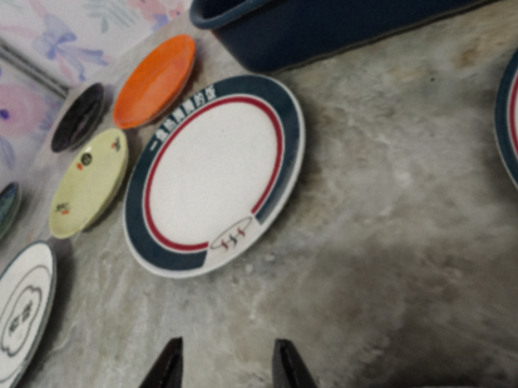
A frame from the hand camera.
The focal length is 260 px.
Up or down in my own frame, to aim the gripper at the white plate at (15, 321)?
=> Go down.
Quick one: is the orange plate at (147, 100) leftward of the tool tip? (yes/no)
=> Yes
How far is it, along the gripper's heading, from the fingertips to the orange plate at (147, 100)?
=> Close to 31.2 cm.
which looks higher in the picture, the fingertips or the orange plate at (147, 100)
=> In the picture, the orange plate at (147, 100) appears higher than the fingertips.
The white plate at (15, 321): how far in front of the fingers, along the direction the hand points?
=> 15.7 cm in the pointing direction.
